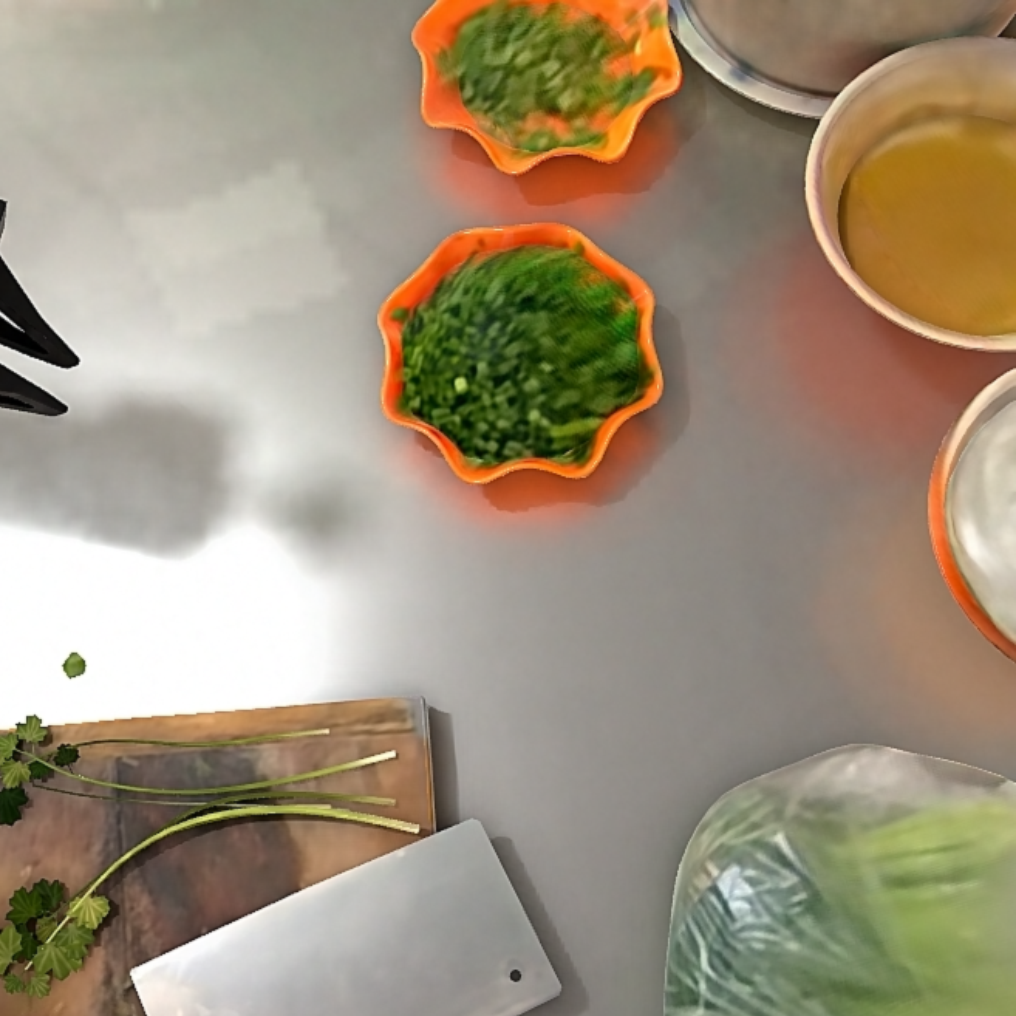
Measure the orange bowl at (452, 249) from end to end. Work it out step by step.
Real size ≈ 14.9 cm
Opposite edges: (385, 361), (653, 344)
Apparent size = √((653 − 385)² + (361 − 344)²) = 269 px
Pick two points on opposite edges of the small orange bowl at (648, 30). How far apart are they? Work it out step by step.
Real size ≈ 15.4 cm
Opposite edges: (422, 88), (680, 88)
Apparent size = 680 − 422 = 258 px
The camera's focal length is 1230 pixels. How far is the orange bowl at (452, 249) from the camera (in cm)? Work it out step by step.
Depth = focal length × real size ÷ apparent size = 1230 × 14.9 ÷ 269 = 68.1 cm
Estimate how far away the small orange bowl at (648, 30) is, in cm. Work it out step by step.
Depth = focal length × real size ÷ apparent size = 1230 × 15.4 ÷ 258 = 73.4 cm
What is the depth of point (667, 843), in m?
0.645
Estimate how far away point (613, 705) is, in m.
0.666
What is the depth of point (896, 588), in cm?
67.2
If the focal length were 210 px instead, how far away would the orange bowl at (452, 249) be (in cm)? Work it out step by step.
Depth = focal length × real size ÷ apparent size = 210 × 14.9 ÷ 269 = 11.6 cm
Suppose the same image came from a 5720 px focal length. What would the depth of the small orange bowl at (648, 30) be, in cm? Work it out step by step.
Depth = focal length × real size ÷ apparent size = 5720 × 15.4 ÷ 258 = 341.4 cm
